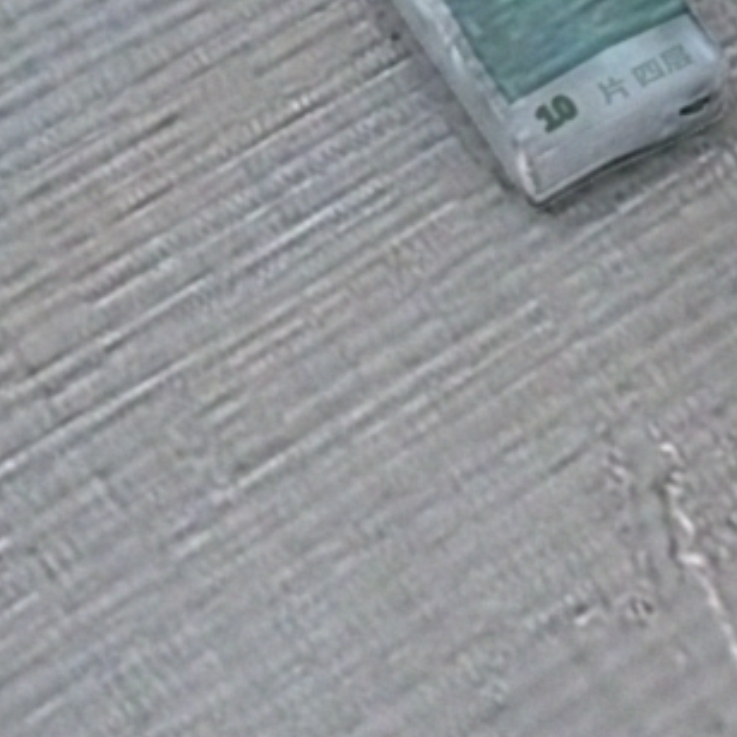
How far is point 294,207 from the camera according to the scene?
44.6cm

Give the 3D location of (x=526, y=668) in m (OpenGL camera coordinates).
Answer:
(0.033, -0.063, -0.388)

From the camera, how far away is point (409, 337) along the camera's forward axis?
0.427m

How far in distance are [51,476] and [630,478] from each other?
0.128 m

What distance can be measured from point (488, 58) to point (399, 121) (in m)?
0.033

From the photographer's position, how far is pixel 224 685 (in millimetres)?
394

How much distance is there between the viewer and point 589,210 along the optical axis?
1.435ft

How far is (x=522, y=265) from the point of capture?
17.04 inches

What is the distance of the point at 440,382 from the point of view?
1.383 ft

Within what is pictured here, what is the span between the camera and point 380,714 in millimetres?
387

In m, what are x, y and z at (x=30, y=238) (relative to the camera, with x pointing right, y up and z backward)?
(-0.079, 0.030, -0.450)

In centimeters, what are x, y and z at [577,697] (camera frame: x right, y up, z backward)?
(4.3, -6.9, -38.5)

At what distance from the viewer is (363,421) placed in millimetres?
419

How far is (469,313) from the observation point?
0.428 metres
